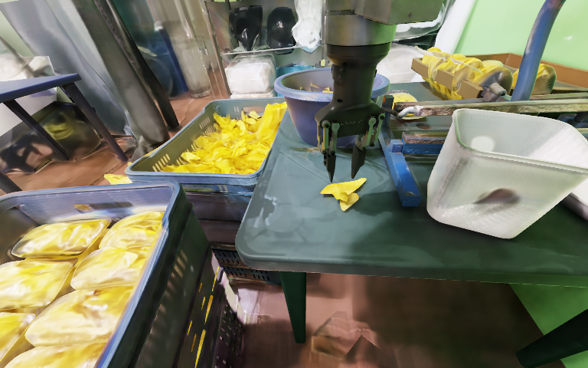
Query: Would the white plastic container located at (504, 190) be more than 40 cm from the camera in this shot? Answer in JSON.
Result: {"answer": false}
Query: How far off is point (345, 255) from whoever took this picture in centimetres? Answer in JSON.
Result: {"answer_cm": 29.9}
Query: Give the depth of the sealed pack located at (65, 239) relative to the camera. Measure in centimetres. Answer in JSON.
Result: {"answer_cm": 41.2}
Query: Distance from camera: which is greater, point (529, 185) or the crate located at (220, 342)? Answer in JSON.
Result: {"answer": "crate located at (220, 342)"}
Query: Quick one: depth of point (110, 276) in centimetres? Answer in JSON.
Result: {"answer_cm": 34.3}
